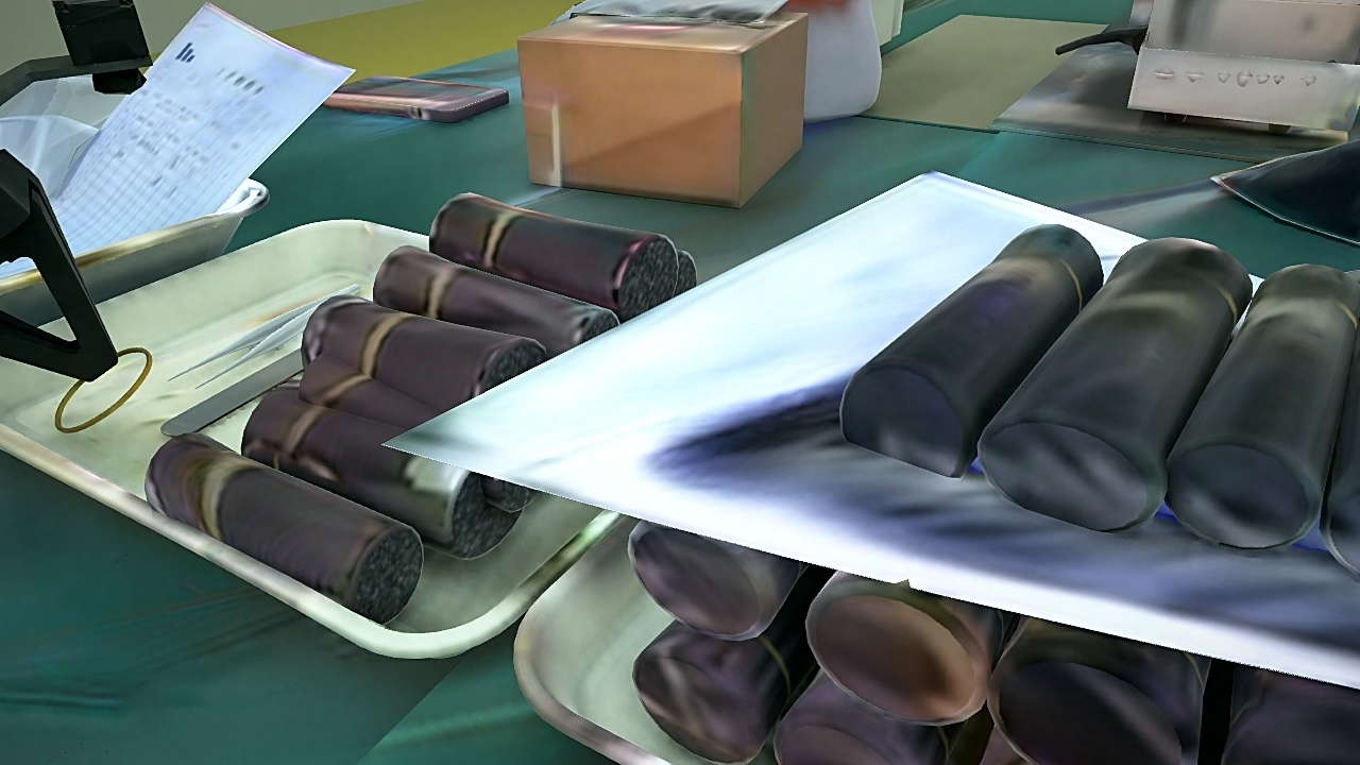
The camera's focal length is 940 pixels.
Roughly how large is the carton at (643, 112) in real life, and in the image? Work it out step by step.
Physical size: about 21.1 cm
Endpoints: (524, 115), (804, 109)
Size in pixels = sqrt((804 - 524)^2 + (115 - 109)^2) = 280 px
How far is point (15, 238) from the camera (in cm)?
33.8
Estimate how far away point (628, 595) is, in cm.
27.7
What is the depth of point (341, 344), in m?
0.336
